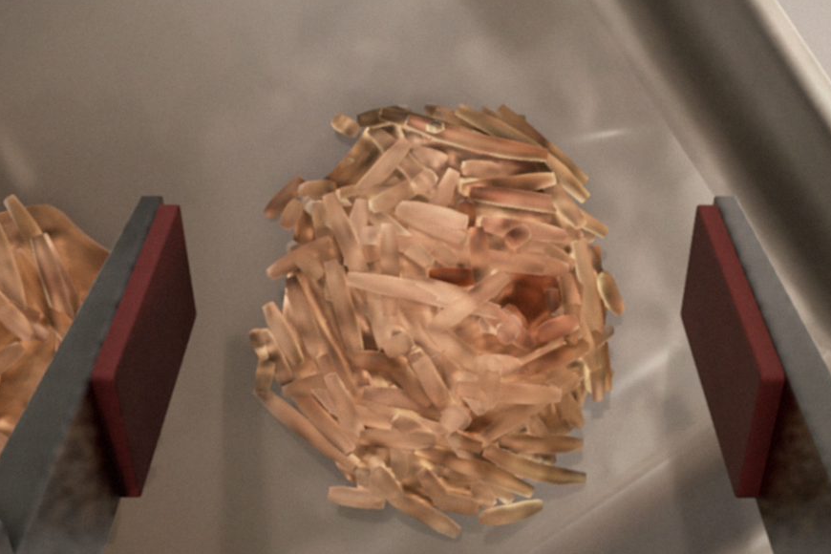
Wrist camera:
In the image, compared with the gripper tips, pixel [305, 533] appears lower.
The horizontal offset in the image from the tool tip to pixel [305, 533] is 28 millimetres left.
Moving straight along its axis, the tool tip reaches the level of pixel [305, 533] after 6 millimetres.
